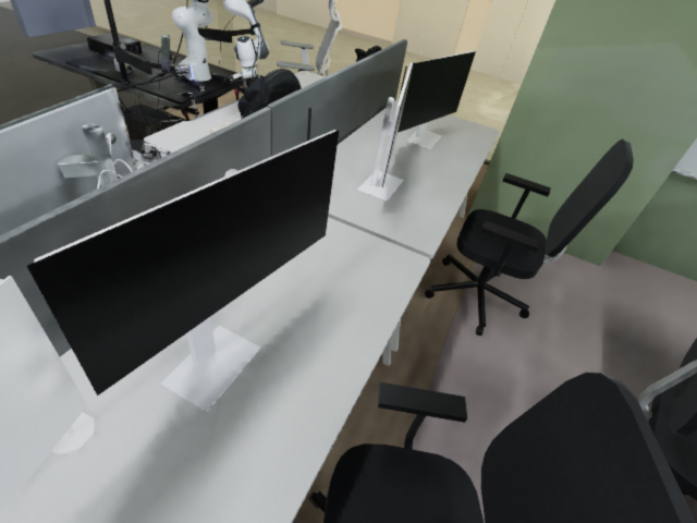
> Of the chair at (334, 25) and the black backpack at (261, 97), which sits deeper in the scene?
The chair
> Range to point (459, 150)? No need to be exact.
2.4 m
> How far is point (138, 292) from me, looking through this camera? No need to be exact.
0.8 m
